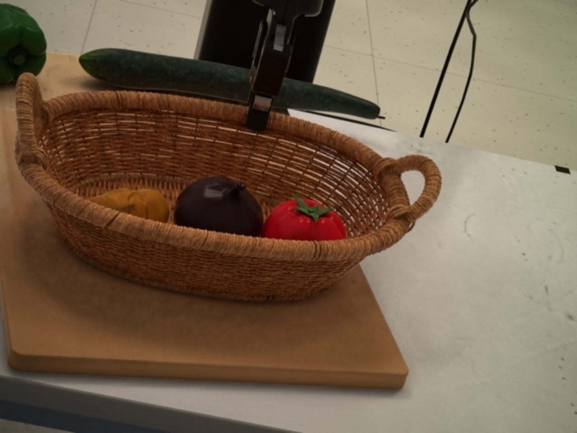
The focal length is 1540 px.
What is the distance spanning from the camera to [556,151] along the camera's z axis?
3135 millimetres

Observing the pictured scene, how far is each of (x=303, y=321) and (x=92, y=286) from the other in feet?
0.643

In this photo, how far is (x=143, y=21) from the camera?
125.74 inches

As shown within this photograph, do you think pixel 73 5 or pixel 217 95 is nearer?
pixel 217 95

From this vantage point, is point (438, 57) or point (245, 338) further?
point (438, 57)

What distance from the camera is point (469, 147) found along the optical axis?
3054 millimetres

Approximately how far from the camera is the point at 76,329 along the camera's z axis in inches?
52.23

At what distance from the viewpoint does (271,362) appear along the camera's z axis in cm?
135.3

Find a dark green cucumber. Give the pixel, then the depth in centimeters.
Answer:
(167,71), 172.5 centimeters

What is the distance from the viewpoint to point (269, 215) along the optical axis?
144.5 centimetres

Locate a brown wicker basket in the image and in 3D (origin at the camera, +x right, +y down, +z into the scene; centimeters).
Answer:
(70, 209), at (-18.9, -0.6, 133.8)

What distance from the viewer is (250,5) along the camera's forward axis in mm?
2085

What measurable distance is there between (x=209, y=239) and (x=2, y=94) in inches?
16.71

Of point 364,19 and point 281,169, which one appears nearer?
point 281,169

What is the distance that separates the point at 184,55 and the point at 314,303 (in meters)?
1.713

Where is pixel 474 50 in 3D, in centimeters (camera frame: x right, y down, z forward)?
(23.8, -21.2, 197.6)

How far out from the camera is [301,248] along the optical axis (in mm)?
1354

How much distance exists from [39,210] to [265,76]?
256 mm

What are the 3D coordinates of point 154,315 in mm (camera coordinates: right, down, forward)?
(-119, 88, 1372)
